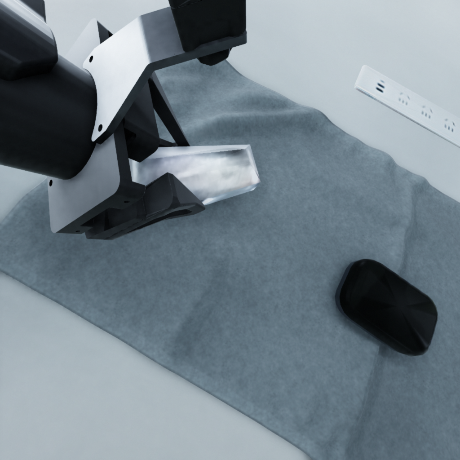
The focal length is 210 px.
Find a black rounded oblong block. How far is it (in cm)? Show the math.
Pixel: (403, 314)
Opposite edges: (369, 334), (406, 280)
Size in the image = sqrt((406 - 369)**2 + (334 - 280)**2) = 65 px
True size ~ 6.5 cm
Distance = focal length * true size / size in the image = 210 * 6.5 / 65 = 21.0 cm
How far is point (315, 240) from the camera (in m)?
0.233
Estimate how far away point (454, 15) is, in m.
0.419
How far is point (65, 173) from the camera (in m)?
0.103
